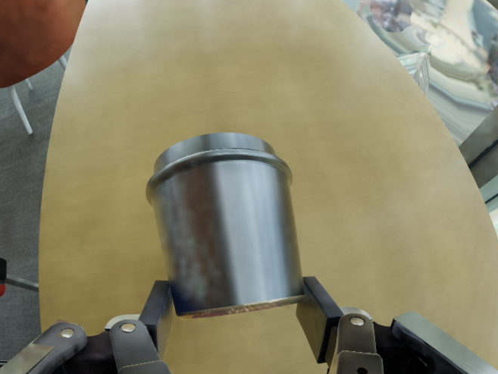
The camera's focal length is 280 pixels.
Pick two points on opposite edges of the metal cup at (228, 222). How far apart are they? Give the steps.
True size: about 5.9 cm
Edges: (157, 231), (293, 214)
Size in the image = sqrt((293 - 157)^2 + (231 - 214)^2) = 137 px
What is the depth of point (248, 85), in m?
0.28
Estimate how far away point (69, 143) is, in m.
0.27
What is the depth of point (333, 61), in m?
0.29
